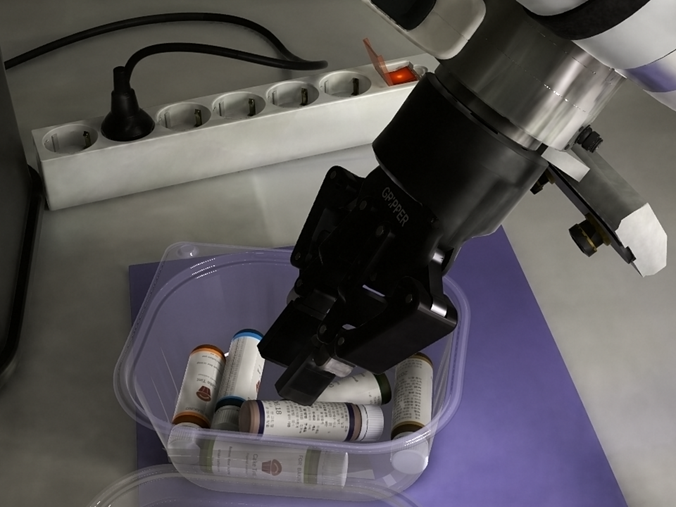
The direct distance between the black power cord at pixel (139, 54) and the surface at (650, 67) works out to 0.471 meters.
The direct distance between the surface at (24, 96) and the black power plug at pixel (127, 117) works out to 0.180 meters.
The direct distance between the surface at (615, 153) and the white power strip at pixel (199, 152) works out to 0.313 meters.
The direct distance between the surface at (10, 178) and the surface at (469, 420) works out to 0.344 meters.
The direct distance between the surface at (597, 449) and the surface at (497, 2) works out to 0.276 meters.
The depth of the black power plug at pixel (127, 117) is 0.914 meters.
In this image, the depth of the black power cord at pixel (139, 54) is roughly 0.885 meters.
